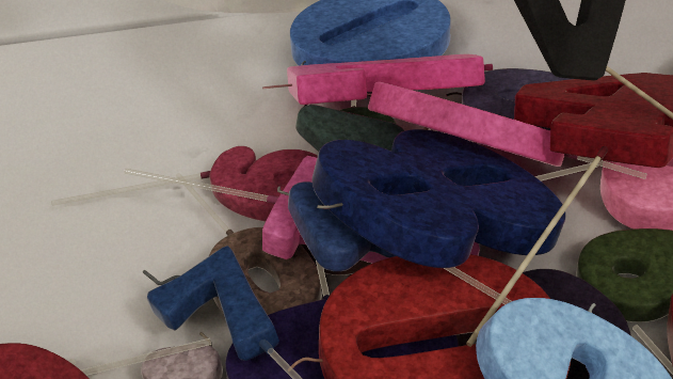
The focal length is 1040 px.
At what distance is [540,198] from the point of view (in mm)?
343

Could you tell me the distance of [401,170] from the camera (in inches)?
13.21

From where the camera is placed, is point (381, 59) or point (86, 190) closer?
point (86, 190)

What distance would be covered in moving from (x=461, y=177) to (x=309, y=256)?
5.8 centimetres

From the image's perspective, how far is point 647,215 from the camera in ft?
1.16

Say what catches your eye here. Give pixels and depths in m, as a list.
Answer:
- light blue number candle (542, 344): 0.280 m
- dark blue number (451, 176): 0.349 m

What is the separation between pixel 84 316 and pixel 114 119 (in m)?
0.11

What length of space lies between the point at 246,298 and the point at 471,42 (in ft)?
0.65

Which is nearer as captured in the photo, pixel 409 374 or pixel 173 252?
pixel 409 374

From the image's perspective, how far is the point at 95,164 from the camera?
1.345 ft

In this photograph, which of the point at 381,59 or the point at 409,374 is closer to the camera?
the point at 409,374

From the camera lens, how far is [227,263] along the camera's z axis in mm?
333

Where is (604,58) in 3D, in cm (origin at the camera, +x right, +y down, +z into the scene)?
(7.4, -3.6, 28.8)

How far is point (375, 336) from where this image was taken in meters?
0.30

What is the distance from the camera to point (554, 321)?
28.5 centimetres

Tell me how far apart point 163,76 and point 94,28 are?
0.06m

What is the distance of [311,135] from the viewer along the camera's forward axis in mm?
376

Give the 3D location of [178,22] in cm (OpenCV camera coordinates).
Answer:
(-7.6, -8.0, 49.5)
